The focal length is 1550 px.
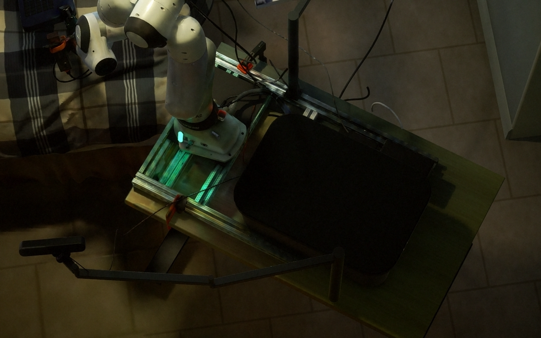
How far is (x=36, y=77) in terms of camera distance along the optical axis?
488.5 centimetres

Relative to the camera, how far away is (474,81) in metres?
5.62

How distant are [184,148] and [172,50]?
57.0 cm

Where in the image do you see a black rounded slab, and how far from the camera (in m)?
(324, 181), 4.489 m

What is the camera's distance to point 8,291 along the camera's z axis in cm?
532.7

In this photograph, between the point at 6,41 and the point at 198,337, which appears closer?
the point at 6,41

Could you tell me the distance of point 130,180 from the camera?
215.83 inches

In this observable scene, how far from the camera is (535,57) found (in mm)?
4950

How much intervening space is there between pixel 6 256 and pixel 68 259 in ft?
4.14

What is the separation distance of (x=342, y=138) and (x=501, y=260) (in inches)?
42.84

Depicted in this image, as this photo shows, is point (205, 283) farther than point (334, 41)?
No

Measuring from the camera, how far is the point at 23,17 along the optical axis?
4734 millimetres

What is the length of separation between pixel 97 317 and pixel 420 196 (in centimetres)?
138.1

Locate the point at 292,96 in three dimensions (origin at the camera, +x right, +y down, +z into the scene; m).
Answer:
(0.068, -0.222, 4.748)

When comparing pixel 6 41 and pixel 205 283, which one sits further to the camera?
pixel 6 41

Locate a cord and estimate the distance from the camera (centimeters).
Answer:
(257, 91), 470.7 centimeters

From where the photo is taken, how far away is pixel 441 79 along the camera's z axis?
5.63 meters

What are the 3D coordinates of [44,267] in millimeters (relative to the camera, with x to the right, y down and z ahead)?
(-782, 341, 5359)

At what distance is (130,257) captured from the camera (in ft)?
17.62
